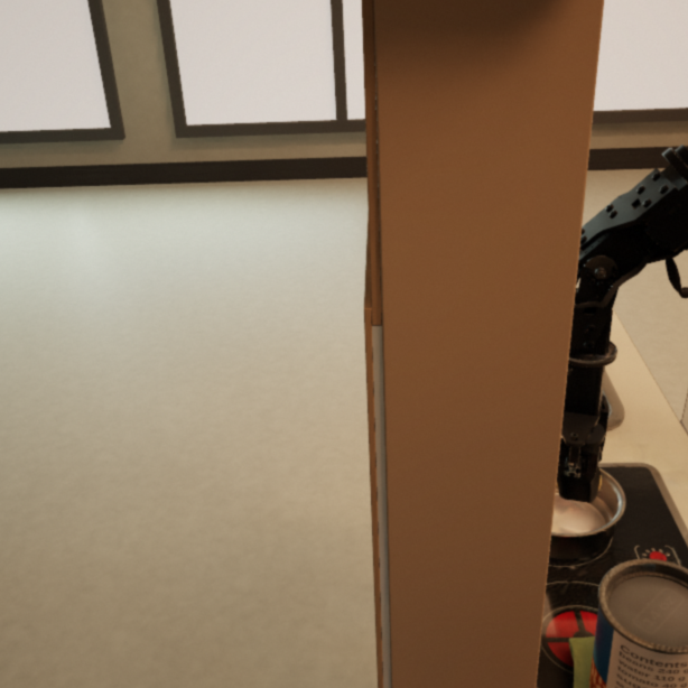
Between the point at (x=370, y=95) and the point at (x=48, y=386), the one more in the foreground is the point at (x=370, y=95).
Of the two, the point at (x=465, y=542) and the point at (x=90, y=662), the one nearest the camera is the point at (x=465, y=542).
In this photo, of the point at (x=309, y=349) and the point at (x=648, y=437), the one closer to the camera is the point at (x=648, y=437).
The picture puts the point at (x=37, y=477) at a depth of 1.86 meters.
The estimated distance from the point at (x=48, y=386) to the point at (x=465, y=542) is 2.05 meters.
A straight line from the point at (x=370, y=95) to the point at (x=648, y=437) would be 0.56 meters long.
